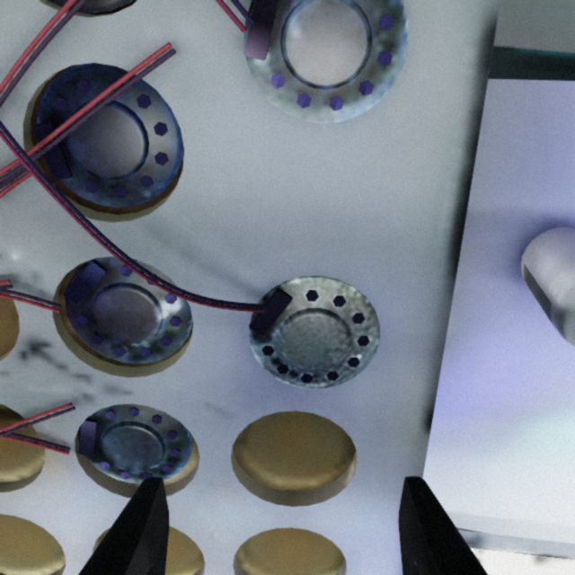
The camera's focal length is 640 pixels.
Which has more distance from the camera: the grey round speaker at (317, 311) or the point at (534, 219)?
The point at (534, 219)
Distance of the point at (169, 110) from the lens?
13.0 centimeters
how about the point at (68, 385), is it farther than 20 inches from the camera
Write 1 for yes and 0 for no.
0
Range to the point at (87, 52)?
12.3 centimeters
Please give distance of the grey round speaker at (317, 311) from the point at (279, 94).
4.7 centimeters
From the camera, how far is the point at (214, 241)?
14.0 centimeters
